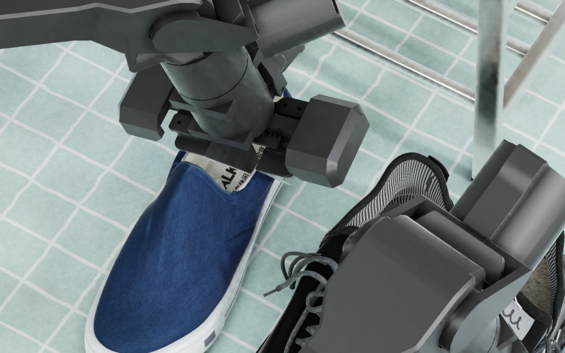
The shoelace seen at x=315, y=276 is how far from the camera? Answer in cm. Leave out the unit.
154
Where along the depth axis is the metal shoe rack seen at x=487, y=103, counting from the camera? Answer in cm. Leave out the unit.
159
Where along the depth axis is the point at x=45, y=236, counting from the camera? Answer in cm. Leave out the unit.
168
